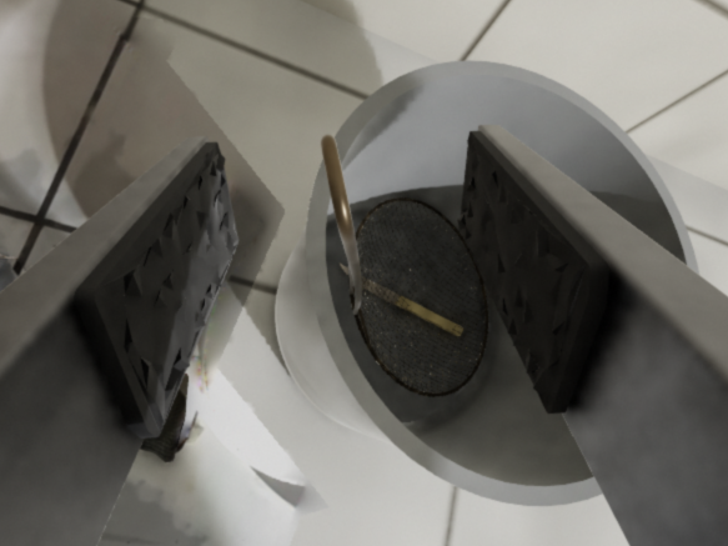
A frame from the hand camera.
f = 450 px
**Question:** For this image, is the camera closer to pixel (185, 13) or not, when compared with pixel (669, 110)?
**Answer:** yep

**Question:** Give me the depth of pixel (259, 29). Round it.
**Answer:** ~62 cm

**Question:** Next, the distance between pixel (473, 270) and pixel (321, 437). Round it.
**Answer:** ~30 cm

**Question:** Ranking pixel (285, 444) and pixel (724, 248) by distance from the camera, which comes out farther?
**Answer:** pixel (724, 248)

**Question:** Please verify whether the lens is less than 30 cm from pixel (321, 437).
**Answer:** nope

**Question:** Say how far pixel (669, 110) is from pixel (185, 13). Round it.
**Answer:** ~73 cm

**Question:** i need the depth for pixel (473, 270)
Round it.
**Answer:** ~63 cm

**Question:** how far away is pixel (285, 444) from pixel (259, 29)
Round it.
**Answer:** ~55 cm

